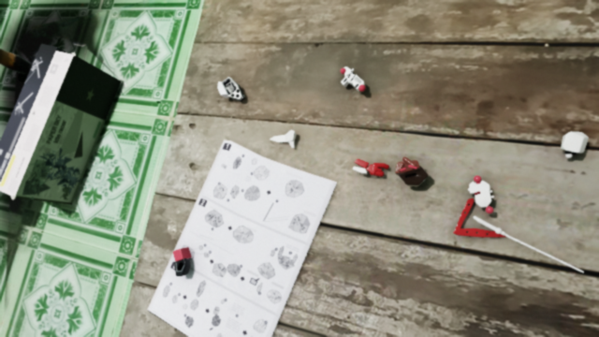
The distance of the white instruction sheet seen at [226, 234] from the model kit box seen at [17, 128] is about 64.1 cm.
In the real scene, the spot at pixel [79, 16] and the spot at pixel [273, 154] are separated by 87.7 cm, point to point.
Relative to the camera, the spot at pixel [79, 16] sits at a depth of 94.0 cm.
